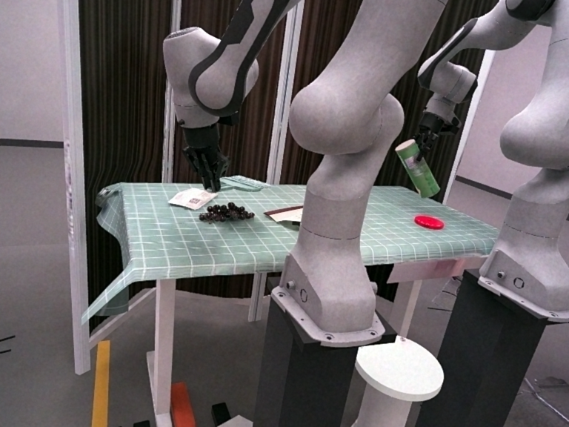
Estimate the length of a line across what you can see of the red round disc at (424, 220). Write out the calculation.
True size ≈ 9.4 cm
Edge pixels: (414, 218), (443, 226)
Apparent size = √((443 - 414)² + (226 - 218)²) = 30 px
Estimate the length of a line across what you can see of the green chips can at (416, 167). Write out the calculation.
True size ≈ 19.2 cm
Edge pixels: (407, 149), (431, 196)
Apparent size = √((431 - 407)² + (196 - 149)²) = 53 px
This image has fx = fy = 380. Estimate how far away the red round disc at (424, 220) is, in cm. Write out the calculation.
Depth = focal length · true size / apparent size = 380 · 9.4 / 30 = 119.1 cm
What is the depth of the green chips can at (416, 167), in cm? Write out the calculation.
Depth = focal length · true size / apparent size = 380 · 19.2 / 53 = 137.7 cm
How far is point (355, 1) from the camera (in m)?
1.625
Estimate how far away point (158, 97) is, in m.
1.472
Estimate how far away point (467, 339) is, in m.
0.944
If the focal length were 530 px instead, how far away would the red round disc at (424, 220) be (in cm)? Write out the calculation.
Depth = focal length · true size / apparent size = 530 · 9.4 / 30 = 166.1 cm
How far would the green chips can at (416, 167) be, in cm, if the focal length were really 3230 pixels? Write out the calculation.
Depth = focal length · true size / apparent size = 3230 · 19.2 / 53 = 1170.1 cm
